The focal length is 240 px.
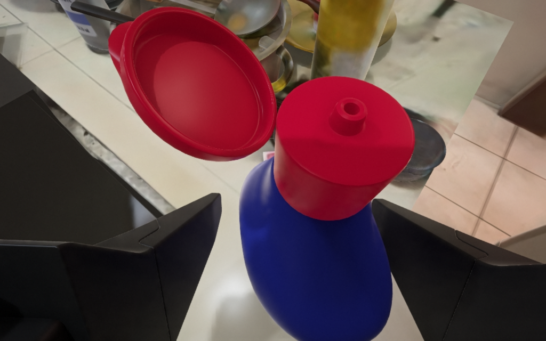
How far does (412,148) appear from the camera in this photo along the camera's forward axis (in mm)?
43

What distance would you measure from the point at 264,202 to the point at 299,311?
0.03m

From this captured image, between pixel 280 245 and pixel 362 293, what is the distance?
0.98 inches

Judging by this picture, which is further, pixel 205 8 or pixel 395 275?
pixel 205 8

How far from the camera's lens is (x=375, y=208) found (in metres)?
0.10

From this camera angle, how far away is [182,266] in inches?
2.90

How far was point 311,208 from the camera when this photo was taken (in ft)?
0.17

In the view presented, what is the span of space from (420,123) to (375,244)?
0.31 m

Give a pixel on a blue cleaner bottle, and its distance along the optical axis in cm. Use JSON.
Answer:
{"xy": [302, 212], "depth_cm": 5.6}

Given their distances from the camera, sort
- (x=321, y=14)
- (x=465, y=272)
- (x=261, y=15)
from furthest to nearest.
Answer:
(x=261, y=15)
(x=321, y=14)
(x=465, y=272)

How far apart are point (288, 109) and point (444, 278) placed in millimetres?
65

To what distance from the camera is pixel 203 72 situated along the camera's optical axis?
1.70 inches

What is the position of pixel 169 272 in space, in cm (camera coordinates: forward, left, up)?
(6.7, 2.9, -2.8)

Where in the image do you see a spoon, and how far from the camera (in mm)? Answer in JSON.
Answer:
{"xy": [121, 20], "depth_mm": 290}

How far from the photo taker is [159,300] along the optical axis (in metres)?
0.06

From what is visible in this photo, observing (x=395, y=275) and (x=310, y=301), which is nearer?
(x=310, y=301)

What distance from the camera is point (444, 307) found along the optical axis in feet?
0.22

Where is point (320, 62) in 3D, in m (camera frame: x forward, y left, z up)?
(0.309, -0.060, 0.138)

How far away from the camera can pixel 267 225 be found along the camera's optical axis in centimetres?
7.0
